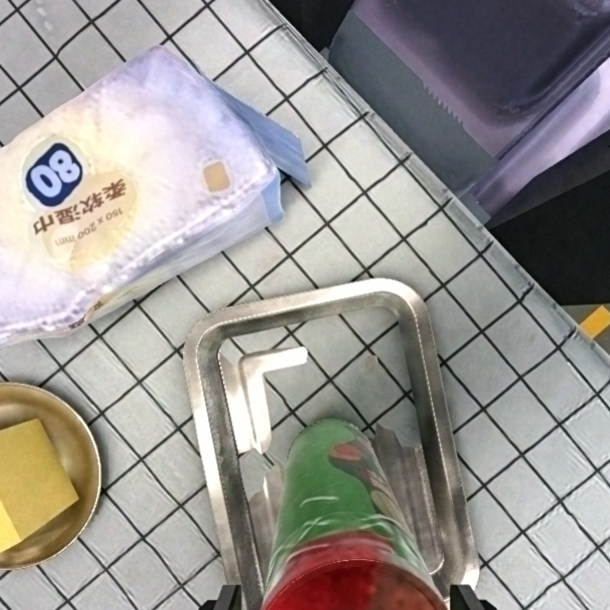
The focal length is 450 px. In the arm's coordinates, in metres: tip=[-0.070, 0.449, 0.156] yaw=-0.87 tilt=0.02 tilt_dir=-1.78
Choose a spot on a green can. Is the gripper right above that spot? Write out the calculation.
Green can: at (331, 508)
Where the gripper would land: (329, 466)
Gap right in the picture ≈ -0.006 m
Gap up in the picture ≈ 0.034 m (measured parallel to the ground, though from here the point appears below the landing spot)
Picture right, in the arm's axes = (cos(yaw), sin(yaw)) = (cos(-0.87), sin(-0.87)) = (0.645, -0.764)
Picture up, in the arm's axes = (-sin(yaw), cos(yaw)) = (0.764, 0.645)
Move = gap right × picture right + gap up × picture up = -0.006 × (0.645, -0.764) + 0.034 × (0.764, 0.645) = (0.022, 0.027) m
Target = tip + move = (-0.070, 0.449) + (0.022, 0.027) = (-0.048, 0.476) m
Distance to move = √(0.022² + 0.027²) = 0.035 m
Lined up (within 0.02 m)? 0.035 ≥ 0.02, so no
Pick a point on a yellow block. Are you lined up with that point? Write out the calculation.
Yellow block: at (22, 492)
Where the gripper would land: (329, 466)
Gap right in the picture ≈ -0.203 m
Gap up in the picture ≈ -0.002 m
Picture right, in the arm's axes = (cos(yaw), sin(yaw)) = (cos(-0.87), sin(-0.87)) = (0.645, -0.764)
Picture up, in the arm's axes = (-sin(yaw), cos(yaw)) = (0.764, 0.645)
Move = gap right × picture right + gap up × picture up = -0.203 × (0.645, -0.764) + (-0.002) × (0.764, 0.645) = (-0.132, 0.154) m
Target = tip + move = (-0.070, 0.449) + (-0.132, 0.154) = (-0.202, 0.603) m
Distance to move = √((-0.132)² + 0.154²) = 0.203 m
Lined up (within 0.02 m)? 0.203 ≥ 0.02, so no
